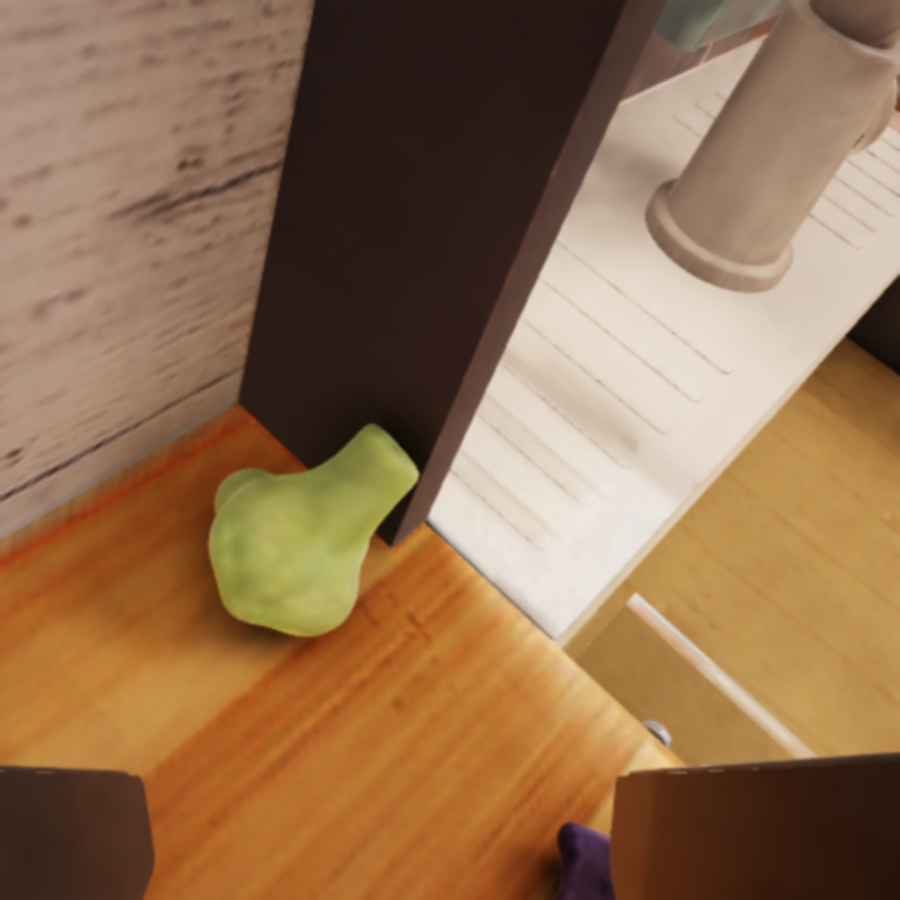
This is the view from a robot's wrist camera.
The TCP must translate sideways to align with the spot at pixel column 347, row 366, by 0.5 inches left.
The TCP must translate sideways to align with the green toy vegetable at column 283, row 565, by 0.8 inches left.
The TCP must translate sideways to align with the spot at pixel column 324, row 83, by 0.5 inches left.
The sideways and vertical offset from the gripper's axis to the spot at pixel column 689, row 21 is 3.0 inches right and 3.3 inches up.
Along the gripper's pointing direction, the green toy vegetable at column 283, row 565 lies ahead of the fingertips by 2.5 inches.
